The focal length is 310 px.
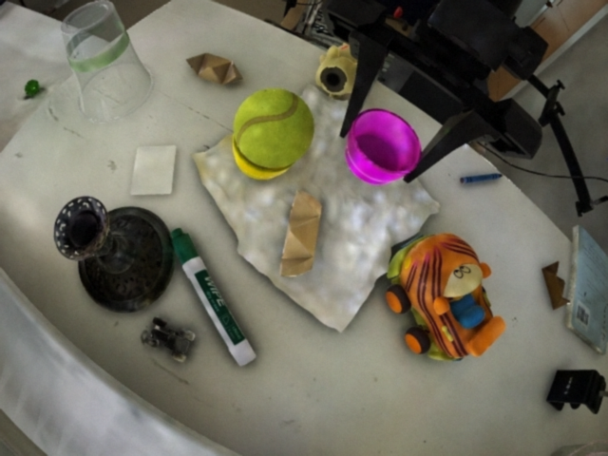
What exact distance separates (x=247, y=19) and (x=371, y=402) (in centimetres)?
47.9

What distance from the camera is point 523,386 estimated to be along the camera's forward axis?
0.28m

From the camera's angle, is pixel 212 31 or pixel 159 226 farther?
pixel 212 31

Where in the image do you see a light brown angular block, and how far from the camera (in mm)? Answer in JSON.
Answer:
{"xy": [307, 230], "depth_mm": 243}

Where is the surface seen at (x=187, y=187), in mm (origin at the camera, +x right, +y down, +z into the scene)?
(-106, -37, 265)

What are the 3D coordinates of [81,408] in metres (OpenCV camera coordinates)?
(-0.138, 0.112, 0.132)

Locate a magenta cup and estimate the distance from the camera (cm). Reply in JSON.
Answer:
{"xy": [390, 144], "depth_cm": 24.7}

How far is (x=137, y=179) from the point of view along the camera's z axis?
25.4cm

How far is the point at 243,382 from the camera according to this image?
22.6cm

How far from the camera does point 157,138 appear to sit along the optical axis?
27.2 cm

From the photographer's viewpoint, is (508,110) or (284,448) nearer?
(508,110)

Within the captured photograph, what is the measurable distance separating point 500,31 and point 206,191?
0.26 metres

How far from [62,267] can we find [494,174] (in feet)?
1.64

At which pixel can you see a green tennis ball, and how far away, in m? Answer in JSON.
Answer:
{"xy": [282, 123], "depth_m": 0.201}

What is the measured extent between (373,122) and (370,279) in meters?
0.14

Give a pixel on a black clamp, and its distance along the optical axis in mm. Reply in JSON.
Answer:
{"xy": [577, 393], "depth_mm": 235}

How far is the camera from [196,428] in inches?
8.04

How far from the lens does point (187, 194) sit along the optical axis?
0.863ft

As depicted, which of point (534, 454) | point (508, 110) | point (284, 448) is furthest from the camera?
point (534, 454)

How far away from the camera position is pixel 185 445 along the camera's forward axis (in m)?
0.14

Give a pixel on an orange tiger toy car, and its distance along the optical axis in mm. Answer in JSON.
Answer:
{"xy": [447, 287], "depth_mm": 224}

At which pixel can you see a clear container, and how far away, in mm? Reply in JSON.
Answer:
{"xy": [95, 61], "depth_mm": 202}

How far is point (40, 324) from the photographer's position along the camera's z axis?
0.462 feet
